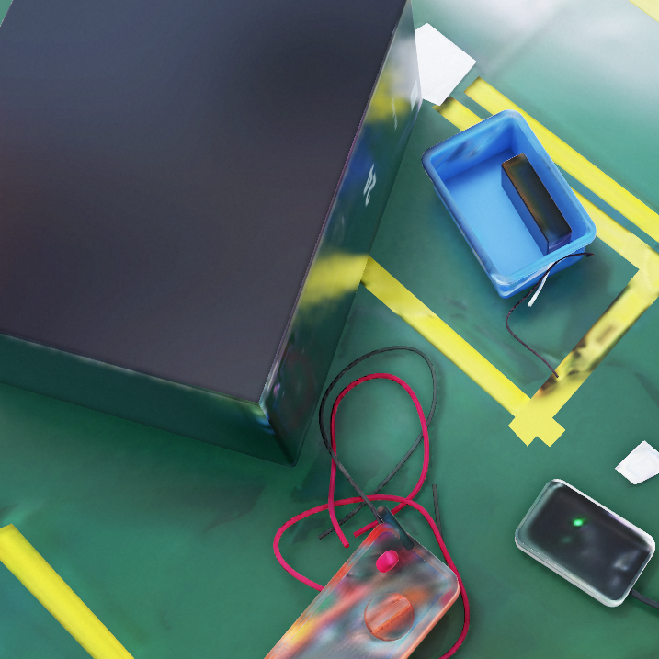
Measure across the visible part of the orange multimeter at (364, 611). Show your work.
Actual size ~ 8.5 cm
Endpoints: (327, 583), (414, 649)
Size in pixels = sqrt((414 - 327)**2 + (649 - 583)**2) = 109 px
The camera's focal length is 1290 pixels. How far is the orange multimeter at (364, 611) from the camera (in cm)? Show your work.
Depth = focal length * actual size / size in pixels = 1290 * 8.5 / 109 = 100.6 cm
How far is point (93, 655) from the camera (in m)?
1.069
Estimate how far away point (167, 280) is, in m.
0.987
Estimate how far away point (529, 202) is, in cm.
112.6
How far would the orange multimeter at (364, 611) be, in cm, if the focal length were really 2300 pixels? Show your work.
Depth = focal length * actual size / size in pixels = 2300 * 8.5 / 109 = 179.4 cm
